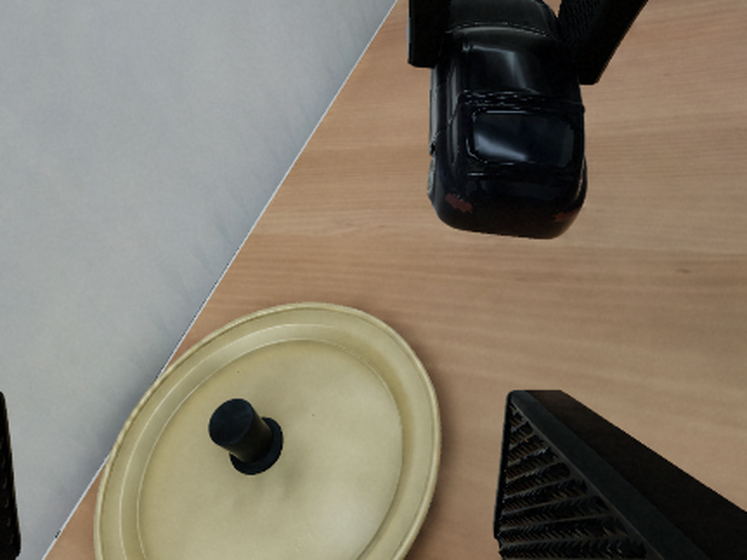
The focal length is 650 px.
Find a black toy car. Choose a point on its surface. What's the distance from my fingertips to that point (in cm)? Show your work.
Where the fingertips would meet: pixel (265, 454), depth ≈ 7.7 cm
Black toy car: pixel (482, 106), depth ≈ 11.6 cm
Ahead = object depth − fingertip depth = 11.6 − 7.7 = 3.9 cm
Right of the fingertips ≈ 3.7 cm
Down from the fingertips ≈ -4.8 cm
Straight-line distance = √(ahead² + right² + down²) = √(3.9² + 3.7² + (-4.8)²) = 7.2 cm
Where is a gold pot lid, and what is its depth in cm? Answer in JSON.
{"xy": [274, 460], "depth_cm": 28.4}
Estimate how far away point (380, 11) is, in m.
0.574
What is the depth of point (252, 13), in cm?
43.5
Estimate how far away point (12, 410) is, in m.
0.303
